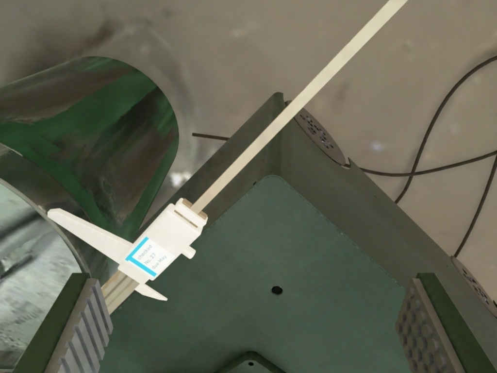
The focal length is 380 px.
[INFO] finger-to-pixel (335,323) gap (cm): 32.1
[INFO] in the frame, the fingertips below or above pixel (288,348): above
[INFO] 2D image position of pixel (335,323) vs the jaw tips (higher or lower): lower
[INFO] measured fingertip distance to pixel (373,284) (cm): 29.0
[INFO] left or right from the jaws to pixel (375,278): right
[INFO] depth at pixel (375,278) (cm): 37.5
